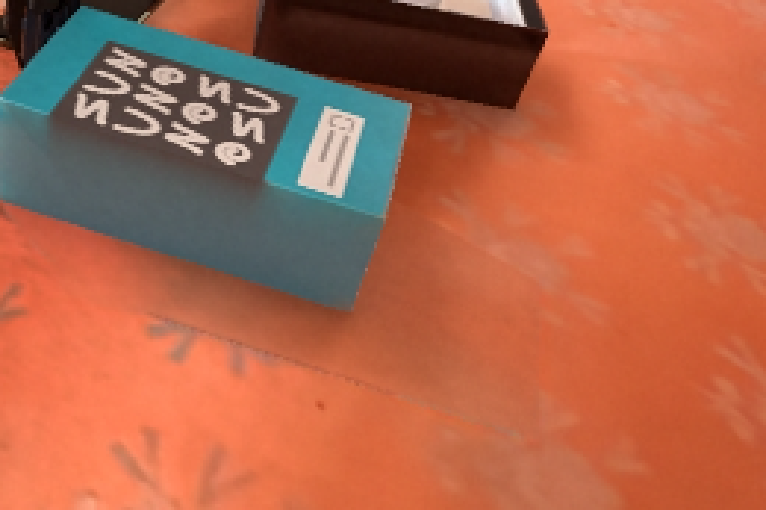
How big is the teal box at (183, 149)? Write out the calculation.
Actual size ≈ 18.4 cm
Endpoints: (2, 94), (388, 211)
Apparent size = √((388 - 2)² + (211 - 94)²) = 403 px
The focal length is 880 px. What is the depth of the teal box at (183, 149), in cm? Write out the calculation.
Depth = focal length · actual size / apparent size = 880 · 18.4 / 403 = 40.2 cm
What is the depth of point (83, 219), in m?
0.439
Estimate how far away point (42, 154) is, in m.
0.418
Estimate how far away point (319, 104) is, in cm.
44.8
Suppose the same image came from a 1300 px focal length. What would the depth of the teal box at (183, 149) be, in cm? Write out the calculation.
Depth = focal length · actual size / apparent size = 1300 · 18.4 / 403 = 59.4 cm
